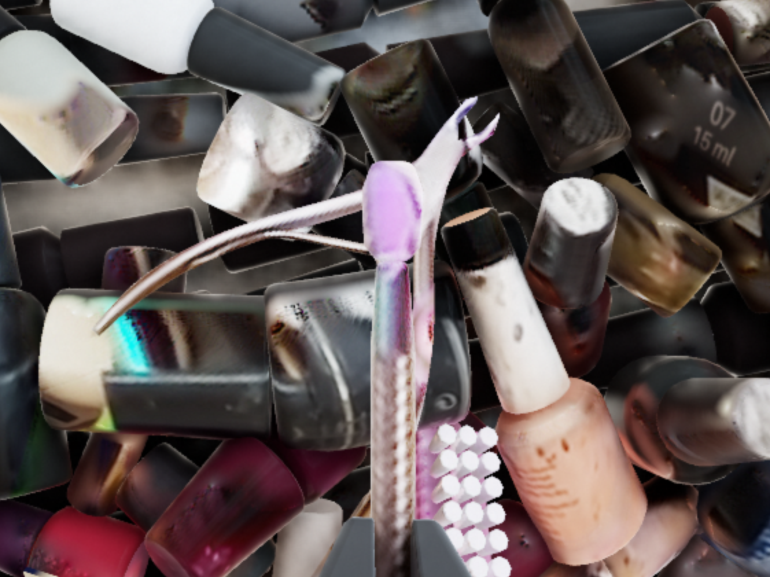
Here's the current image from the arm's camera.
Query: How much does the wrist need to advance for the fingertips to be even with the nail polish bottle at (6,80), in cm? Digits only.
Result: 11.4
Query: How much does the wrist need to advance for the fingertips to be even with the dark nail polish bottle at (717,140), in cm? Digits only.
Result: 11.4
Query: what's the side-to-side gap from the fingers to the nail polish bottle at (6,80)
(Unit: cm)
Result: left: 8.7
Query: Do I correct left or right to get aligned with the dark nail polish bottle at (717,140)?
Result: right
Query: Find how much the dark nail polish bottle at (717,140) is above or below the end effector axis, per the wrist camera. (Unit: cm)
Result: up: 1.2
